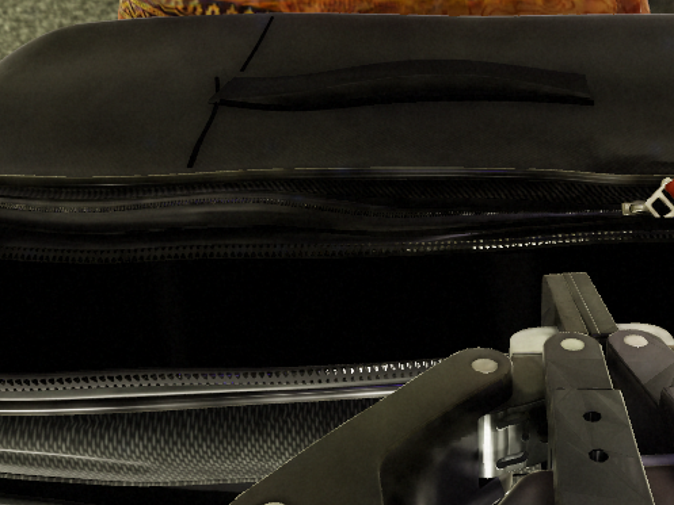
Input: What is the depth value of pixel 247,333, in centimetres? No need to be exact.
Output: 44cm
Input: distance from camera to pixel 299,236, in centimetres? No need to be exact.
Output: 22cm
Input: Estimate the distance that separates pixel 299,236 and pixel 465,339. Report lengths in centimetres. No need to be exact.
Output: 23cm
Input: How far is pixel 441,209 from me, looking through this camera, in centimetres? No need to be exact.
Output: 22cm
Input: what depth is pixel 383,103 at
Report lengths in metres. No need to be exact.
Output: 0.28m
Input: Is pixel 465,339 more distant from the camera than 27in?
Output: no
